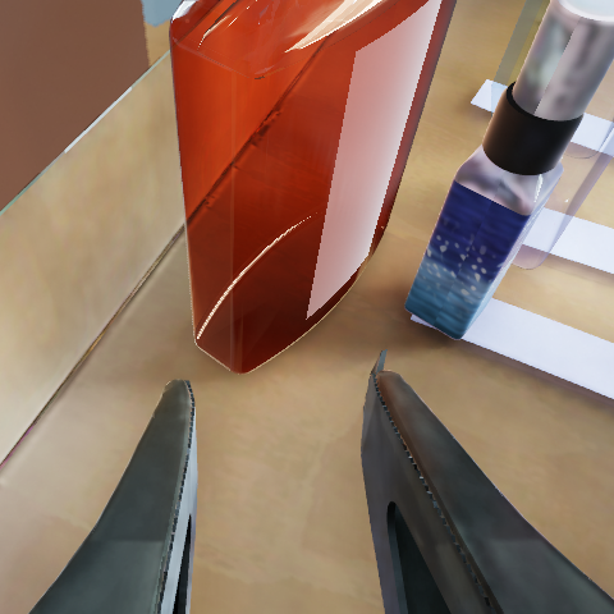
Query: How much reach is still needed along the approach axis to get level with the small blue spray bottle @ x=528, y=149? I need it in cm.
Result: 3.9
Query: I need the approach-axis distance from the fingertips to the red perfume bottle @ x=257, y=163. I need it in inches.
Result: 0.9
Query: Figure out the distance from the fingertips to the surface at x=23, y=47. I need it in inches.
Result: 2.6
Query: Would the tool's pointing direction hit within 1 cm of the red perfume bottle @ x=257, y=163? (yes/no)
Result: no
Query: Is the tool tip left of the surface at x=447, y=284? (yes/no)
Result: yes
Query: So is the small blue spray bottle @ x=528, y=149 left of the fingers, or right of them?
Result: right
